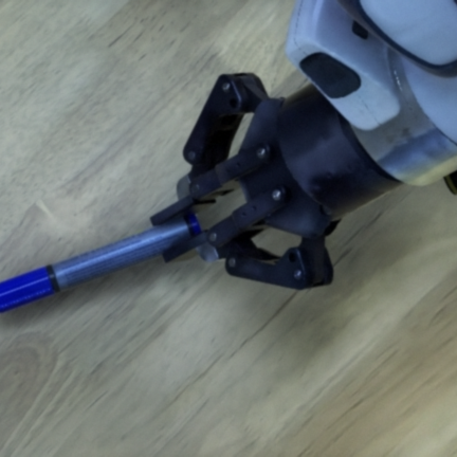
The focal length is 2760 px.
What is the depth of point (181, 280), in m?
1.639
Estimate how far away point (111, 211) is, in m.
1.647
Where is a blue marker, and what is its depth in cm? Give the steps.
Pixel: (113, 257)
Opposite edges: (49, 279), (199, 226)
Apparent size = √((199 - 49)² + (279 - 226)²) = 159 px
Real size ≈ 9.3 cm
Depth = focal length · real size / apparent size = 2760 · 9.3 / 159 = 161.4 cm
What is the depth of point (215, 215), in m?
1.650
